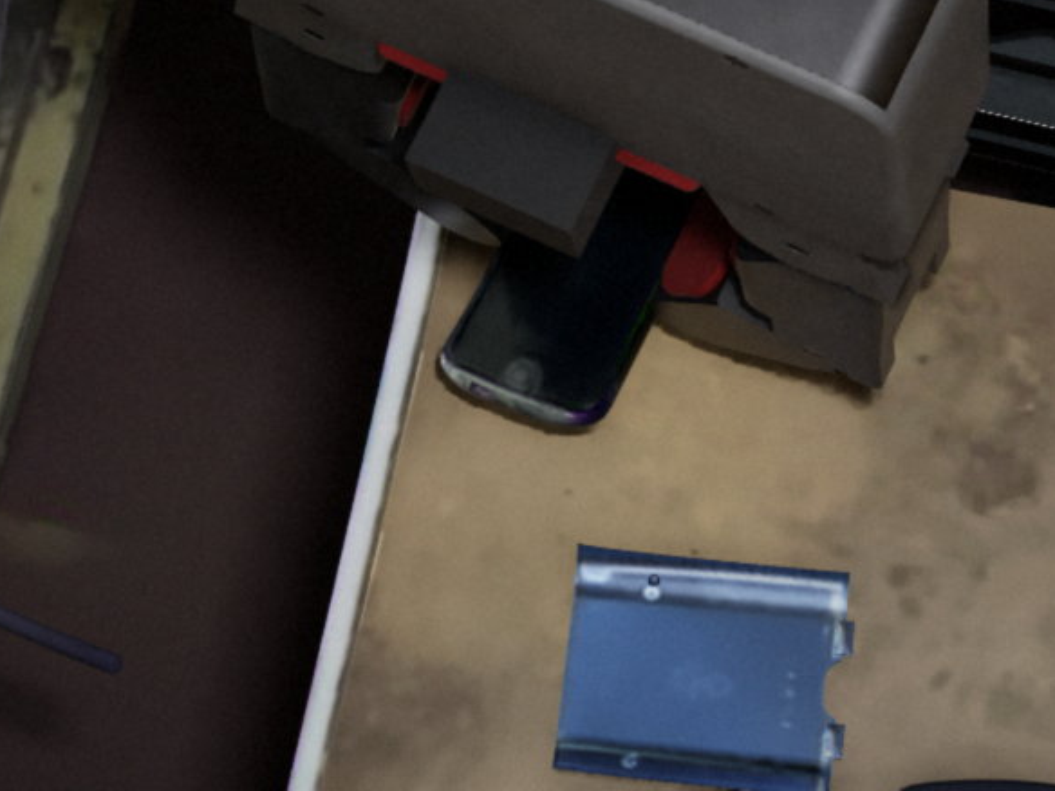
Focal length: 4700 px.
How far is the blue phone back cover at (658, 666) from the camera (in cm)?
119.8
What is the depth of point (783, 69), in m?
0.903
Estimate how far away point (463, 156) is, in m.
1.014
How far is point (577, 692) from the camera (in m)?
1.185
